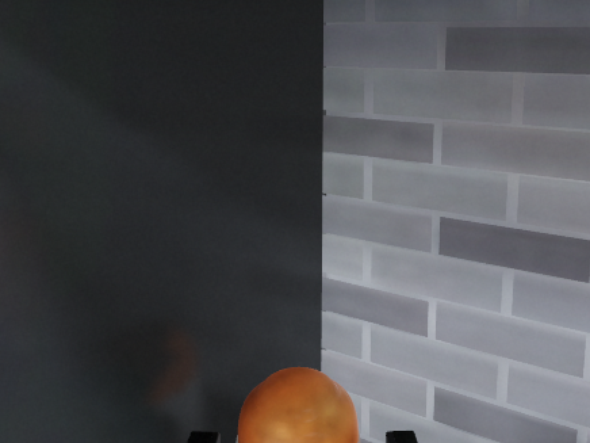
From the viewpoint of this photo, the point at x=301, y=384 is 14.7 cm away.
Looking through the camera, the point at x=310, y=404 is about 14.2 cm away.
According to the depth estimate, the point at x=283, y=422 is 14.0 cm from the camera.
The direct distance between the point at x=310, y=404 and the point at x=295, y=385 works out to 0.6 cm.
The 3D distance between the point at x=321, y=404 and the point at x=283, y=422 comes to 0.9 cm.
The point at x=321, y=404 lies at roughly 14.2 cm from the camera.
